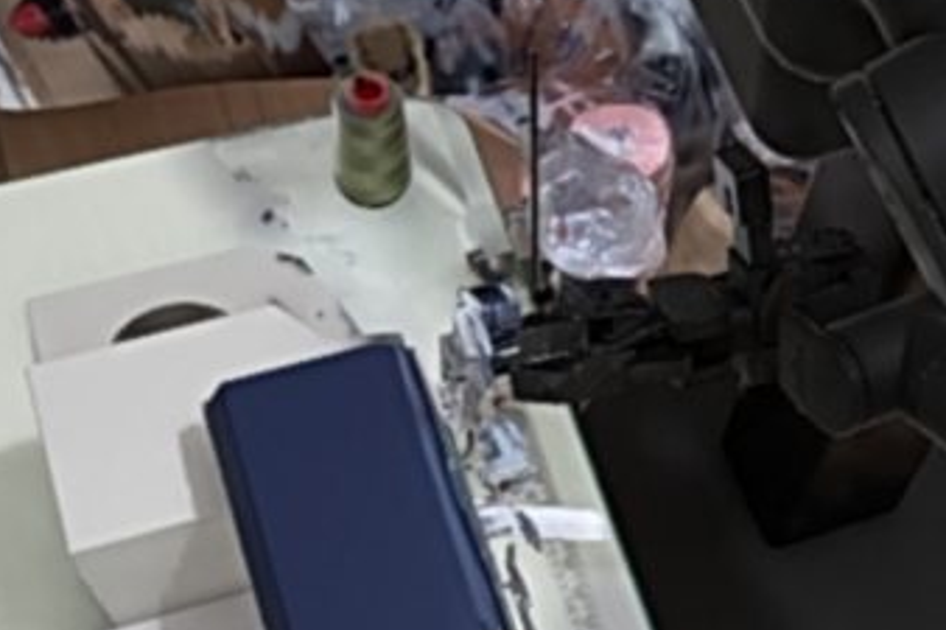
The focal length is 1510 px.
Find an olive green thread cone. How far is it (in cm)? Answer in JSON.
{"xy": [370, 175], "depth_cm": 124.3}
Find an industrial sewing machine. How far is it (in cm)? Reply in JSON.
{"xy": [314, 539], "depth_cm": 83.6}
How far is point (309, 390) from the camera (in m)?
0.87
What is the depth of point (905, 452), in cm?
152.5
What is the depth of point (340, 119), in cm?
119.6
